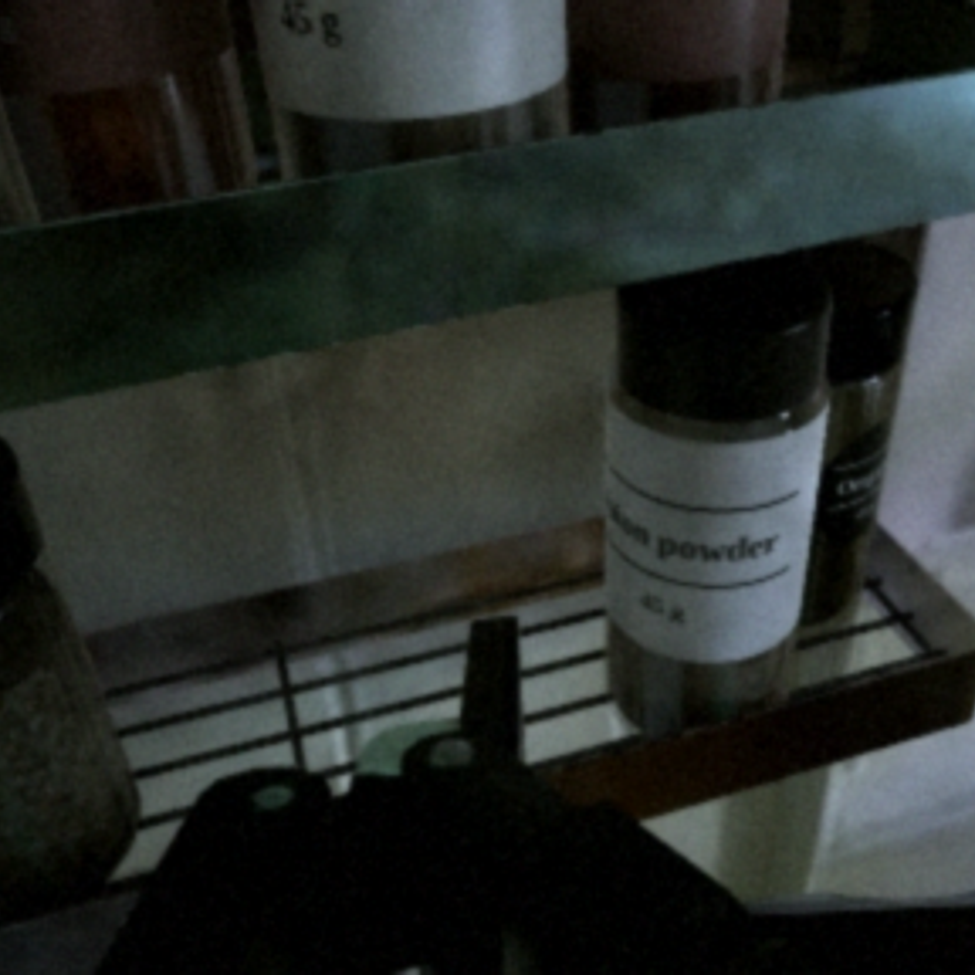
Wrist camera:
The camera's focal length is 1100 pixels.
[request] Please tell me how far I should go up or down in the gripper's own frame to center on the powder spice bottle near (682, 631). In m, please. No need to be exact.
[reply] 0.02 metres down
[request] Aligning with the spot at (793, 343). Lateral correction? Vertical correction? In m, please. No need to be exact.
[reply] 0.01 metres to the right; 0.04 metres up
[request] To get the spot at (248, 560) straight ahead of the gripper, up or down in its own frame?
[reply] down
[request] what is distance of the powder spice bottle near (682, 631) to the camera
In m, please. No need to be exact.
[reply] about 0.22 metres
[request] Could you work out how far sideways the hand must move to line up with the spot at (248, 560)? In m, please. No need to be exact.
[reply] 0.10 metres to the left
